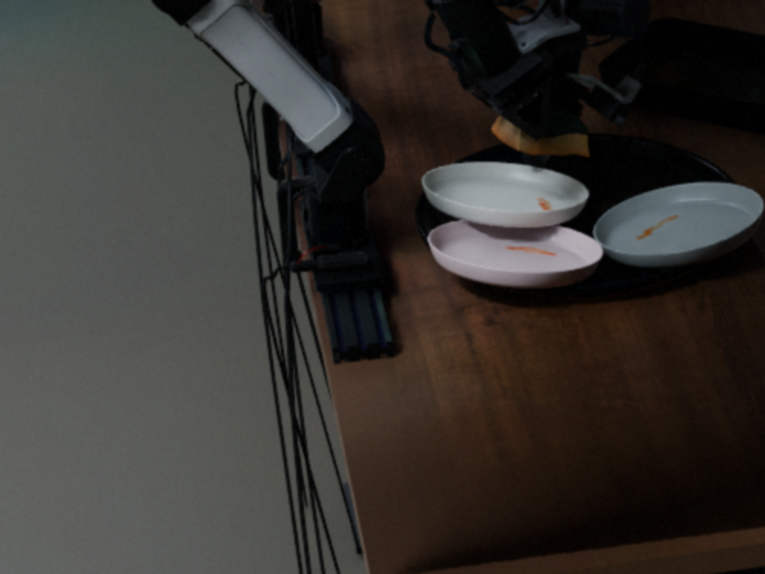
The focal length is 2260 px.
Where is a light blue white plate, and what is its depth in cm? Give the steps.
Location: (646, 223)
Edges: (595, 239), (763, 211)
Span in the image = sqrt((763 - 595)^2 + (239 - 211)^2) = 170 px
Actual span: about 18.2 cm
Distance = focal length * actual span / span in the image = 2260 * 18.2 / 170 = 242.0 cm
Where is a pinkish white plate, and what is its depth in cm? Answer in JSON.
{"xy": [490, 263], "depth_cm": 236.2}
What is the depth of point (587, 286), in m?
2.322
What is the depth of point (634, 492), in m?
2.048
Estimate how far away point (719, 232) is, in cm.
240.3
